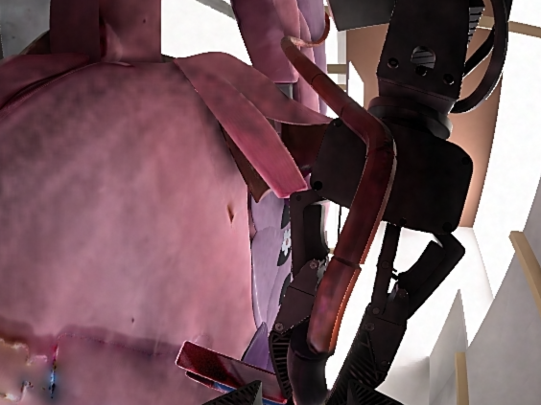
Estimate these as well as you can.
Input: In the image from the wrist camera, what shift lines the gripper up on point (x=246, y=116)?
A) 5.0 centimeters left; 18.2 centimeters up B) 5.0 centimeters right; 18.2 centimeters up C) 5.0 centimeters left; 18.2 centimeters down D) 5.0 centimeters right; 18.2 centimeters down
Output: A) 5.0 centimeters left; 18.2 centimeters up
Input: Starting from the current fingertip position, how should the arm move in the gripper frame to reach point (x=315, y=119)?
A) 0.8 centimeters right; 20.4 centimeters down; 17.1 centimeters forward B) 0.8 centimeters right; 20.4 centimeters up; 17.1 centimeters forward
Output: B) 0.8 centimeters right; 20.4 centimeters up; 17.1 centimeters forward
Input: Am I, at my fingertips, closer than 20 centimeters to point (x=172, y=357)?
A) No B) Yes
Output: B) Yes
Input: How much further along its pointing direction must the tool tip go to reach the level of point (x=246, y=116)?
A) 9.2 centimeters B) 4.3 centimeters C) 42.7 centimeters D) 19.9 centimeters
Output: A) 9.2 centimeters
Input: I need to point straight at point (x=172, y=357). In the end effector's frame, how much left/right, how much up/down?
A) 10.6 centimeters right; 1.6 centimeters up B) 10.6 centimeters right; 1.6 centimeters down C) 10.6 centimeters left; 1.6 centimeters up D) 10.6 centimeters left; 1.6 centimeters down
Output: D) 10.6 centimeters left; 1.6 centimeters down
